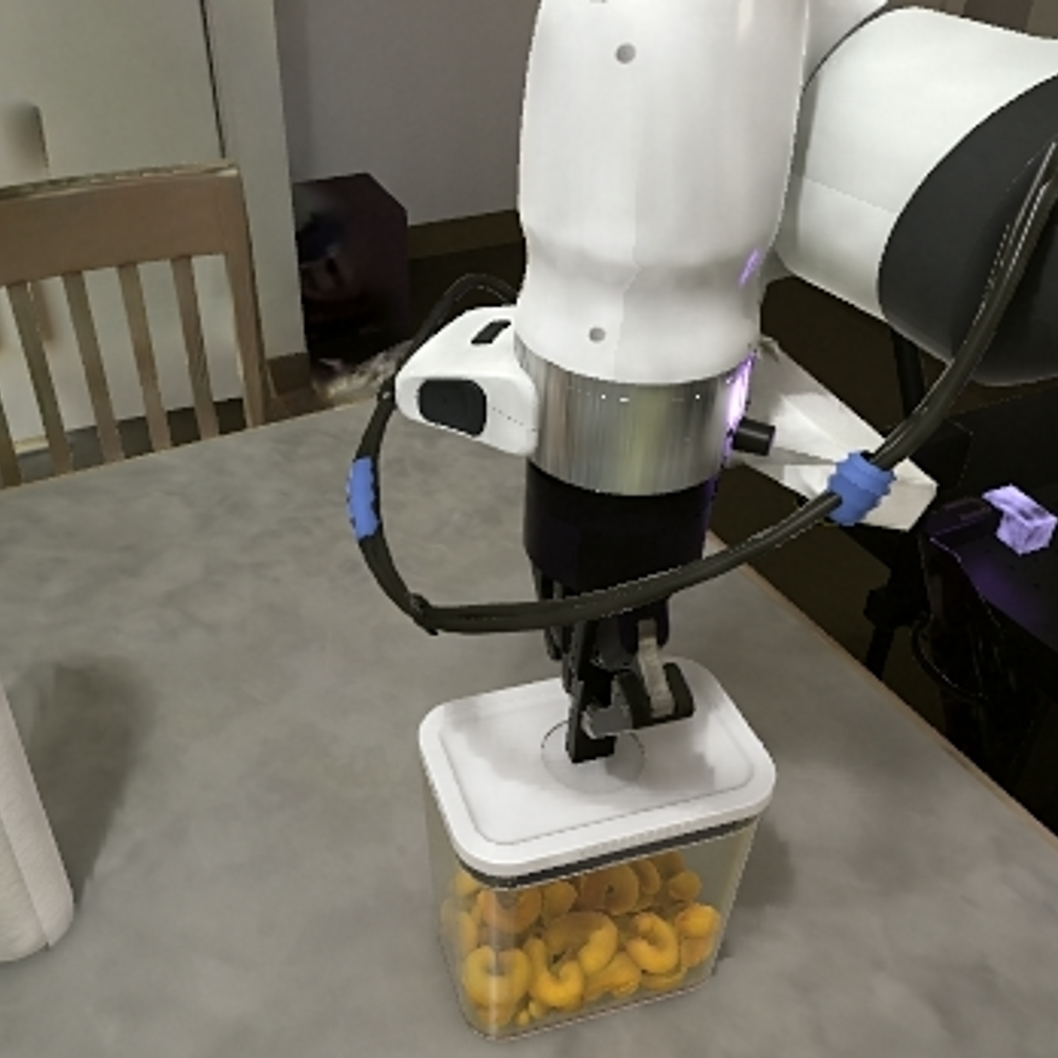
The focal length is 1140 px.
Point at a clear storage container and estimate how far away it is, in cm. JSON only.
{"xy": [667, 947], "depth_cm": 58.7}
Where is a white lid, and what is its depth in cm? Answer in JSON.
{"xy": [719, 770], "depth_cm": 54.3}
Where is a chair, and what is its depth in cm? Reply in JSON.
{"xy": [183, 205], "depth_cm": 131.9}
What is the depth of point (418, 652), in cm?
84.9
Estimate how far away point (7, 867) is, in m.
0.606
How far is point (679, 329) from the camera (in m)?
0.372
